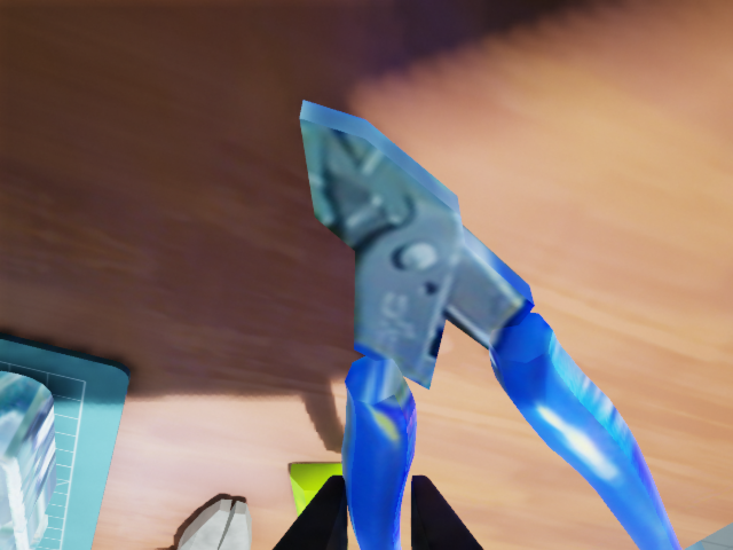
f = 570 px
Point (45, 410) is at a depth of 6.4 inches.
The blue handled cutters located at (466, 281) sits 3.0 inches from the camera.
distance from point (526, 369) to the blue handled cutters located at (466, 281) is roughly 0.6 inches
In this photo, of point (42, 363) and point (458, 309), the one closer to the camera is point (458, 309).
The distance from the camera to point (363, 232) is 2.8 inches.
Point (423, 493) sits 3.9 inches from the camera.
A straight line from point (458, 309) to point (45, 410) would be 5.4 inches long.
